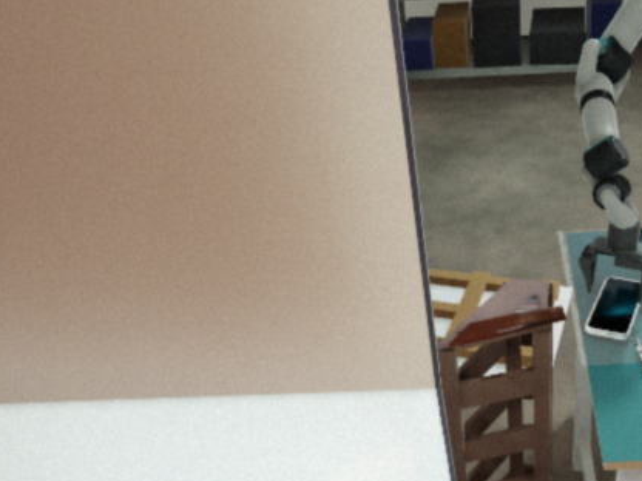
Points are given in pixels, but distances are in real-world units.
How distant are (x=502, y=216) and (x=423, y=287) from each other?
2.027 meters

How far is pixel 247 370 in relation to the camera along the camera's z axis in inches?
45.51

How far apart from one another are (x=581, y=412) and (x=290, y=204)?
1162 millimetres

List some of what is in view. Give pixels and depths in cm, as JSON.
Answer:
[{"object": "reddish-brown board", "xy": [496, 327], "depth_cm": 137.2}, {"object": "slatted wooden crate", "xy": [489, 454], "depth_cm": 158.2}, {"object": "white phone", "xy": [604, 315], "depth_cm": 130.8}]

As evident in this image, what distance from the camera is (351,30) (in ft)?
2.705

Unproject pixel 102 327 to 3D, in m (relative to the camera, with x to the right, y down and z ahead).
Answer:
(-0.312, 0.127, 1.146)

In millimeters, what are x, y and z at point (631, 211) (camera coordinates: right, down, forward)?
(546, -51, 1265)

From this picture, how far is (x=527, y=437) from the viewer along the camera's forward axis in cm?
156.2

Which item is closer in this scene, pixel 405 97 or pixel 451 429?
pixel 405 97

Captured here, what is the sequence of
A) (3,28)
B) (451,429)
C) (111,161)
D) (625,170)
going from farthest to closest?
(625,170) > (451,429) > (111,161) > (3,28)

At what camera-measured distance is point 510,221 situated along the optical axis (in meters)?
2.914

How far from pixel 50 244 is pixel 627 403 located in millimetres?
889

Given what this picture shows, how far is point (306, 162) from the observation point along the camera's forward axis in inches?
36.60

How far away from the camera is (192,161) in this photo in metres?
0.955

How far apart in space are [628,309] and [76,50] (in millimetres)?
986

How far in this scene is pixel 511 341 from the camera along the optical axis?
158.5cm

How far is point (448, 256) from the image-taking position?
279.4cm

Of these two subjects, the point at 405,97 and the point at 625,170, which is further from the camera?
the point at 625,170
